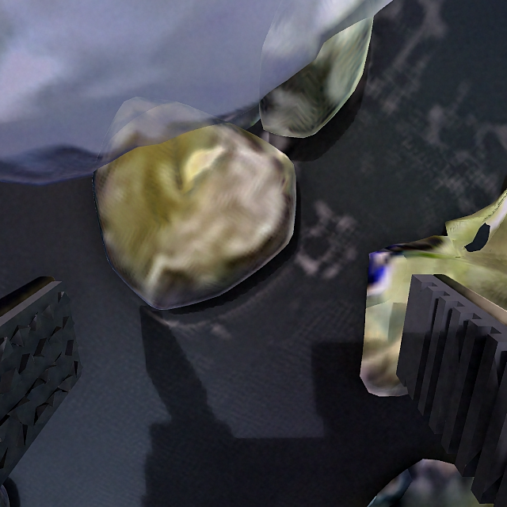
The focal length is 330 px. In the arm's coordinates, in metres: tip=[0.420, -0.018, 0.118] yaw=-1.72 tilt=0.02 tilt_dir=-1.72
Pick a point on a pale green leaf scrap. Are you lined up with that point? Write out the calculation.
Pale green leaf scrap: at (317, 86)
Going straight down, the gripper lands at: (243, 276)
Gap right in the picture ≈ 0.017 m
Gap up in the picture ≈ 0.049 m
Picture right, in the arm's axes = (cos(yaw), sin(yaw)) = (cos(-1.72), sin(-1.72)) = (-0.149, -0.989)
Picture up, in the arm's axes = (-sin(yaw), cos(yaw)) = (0.989, -0.149)
Move = gap right · picture right + gap up · picture up = 0.017 · (-0.149, -0.989) + 0.049 · (0.989, -0.149) = (0.046, -0.024) m
Goal = tip + move = (0.420, -0.018) + (0.046, -0.024) = (0.466, -0.042) m
Distance to move = √(0.046² + (-0.024)²) = 0.052 m
Lined up (within 0.02 m)? 0.052 ≥ 0.02, so no
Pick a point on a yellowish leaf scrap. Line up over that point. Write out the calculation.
Yellowish leaf scrap: at (150, 198)
Going straight down, the gripper lands at: (243, 276)
Gap right in the picture ≈ -0.022 m
Gap up in the picture ≈ 0.024 m
Picture right, in the arm's axes = (cos(yaw), sin(yaw)) = (cos(-1.72), sin(-1.72)) = (-0.149, -0.989)
Picture up, in the arm's axes = (-sin(yaw), cos(yaw)) = (0.989, -0.149)
Move = gap right · picture right + gap up · picture up = -0.022 · (-0.149, -0.989) + 0.024 · (0.989, -0.149) = (0.027, 0.018) m
Goal = tip + move = (0.420, -0.018) + (0.027, 0.018) = (0.447, 0.000) m
Distance to move = √(0.027² + 0.018²) = 0.032 m
Lined up before moving (within 0.02 m)? 0.032 ≥ 0.02, so no
